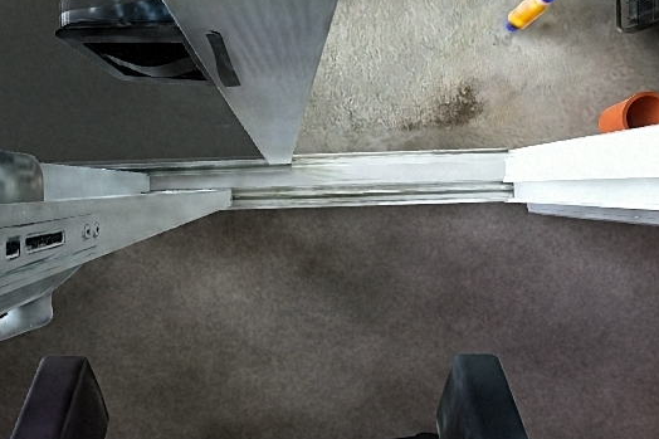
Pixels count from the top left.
1. How far is pixel (286, 89) laterally from where the fingertips are? Use centimeters. Tell me briefly.
For pixel (286, 89): 0.4 centimeters to the right.
2. please estimate depth for pixel (286, 89)
Use centimeters. Tell me briefly.
About 28.2 centimeters from the camera.
